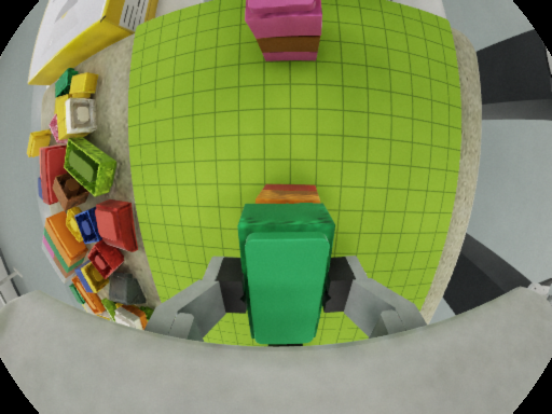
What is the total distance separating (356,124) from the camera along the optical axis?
12.1 cm

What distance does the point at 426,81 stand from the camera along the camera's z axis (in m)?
0.105

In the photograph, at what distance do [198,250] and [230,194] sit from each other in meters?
0.054

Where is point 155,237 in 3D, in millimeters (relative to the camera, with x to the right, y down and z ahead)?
(-101, 26, 161)

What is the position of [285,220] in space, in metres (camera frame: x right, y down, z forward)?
(0.003, 0.004, 0.071)

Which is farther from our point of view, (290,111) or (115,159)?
(115,159)

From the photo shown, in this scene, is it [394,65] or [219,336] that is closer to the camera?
[394,65]

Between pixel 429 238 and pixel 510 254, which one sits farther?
pixel 510 254

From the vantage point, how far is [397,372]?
29mm

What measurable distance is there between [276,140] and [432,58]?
0.131 meters

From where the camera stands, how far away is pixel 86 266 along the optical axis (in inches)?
6.55

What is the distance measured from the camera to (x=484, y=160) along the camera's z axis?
29.69 inches

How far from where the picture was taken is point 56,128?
0.427ft

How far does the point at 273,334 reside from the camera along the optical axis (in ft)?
0.274

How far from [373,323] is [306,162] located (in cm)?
9.8

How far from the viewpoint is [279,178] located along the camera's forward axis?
0.136 m
